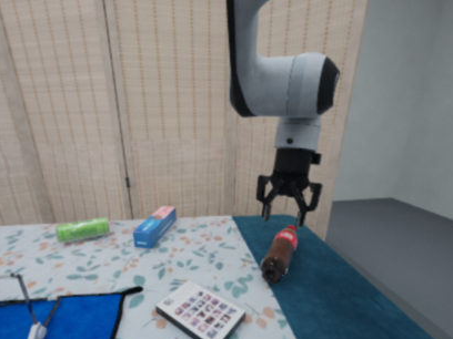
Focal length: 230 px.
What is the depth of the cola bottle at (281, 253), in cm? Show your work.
Physical span: about 5.3 cm
Endpoints: (270, 248), (290, 258)
Span in pixels = sqrt((290 - 270)^2 + (258 - 248)^2) = 22 px
Distance from the camera = focal length * physical span / span in pixels = 230 * 5.3 / 22 = 55.4 cm
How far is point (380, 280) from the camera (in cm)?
161.7
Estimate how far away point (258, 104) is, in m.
0.405
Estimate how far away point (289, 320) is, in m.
0.429
